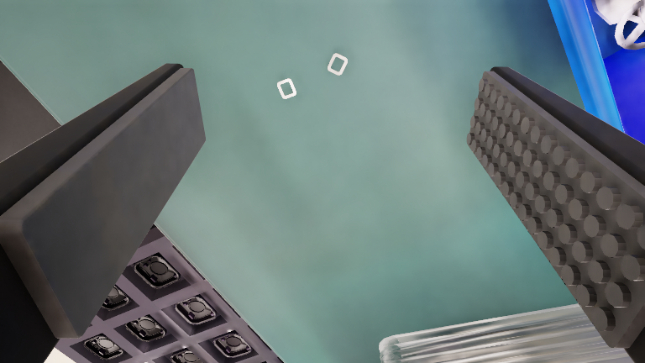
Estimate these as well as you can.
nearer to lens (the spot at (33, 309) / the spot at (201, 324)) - The spot at (33, 309).
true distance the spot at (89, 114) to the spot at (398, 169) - 11.1 cm.
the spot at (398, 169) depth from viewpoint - 15.1 cm.
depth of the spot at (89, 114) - 6.5 cm.
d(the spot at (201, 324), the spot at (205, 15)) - 51.3 cm.
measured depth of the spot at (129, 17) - 12.2 cm.
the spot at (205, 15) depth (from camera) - 12.1 cm.
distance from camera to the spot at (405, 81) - 13.2 cm.
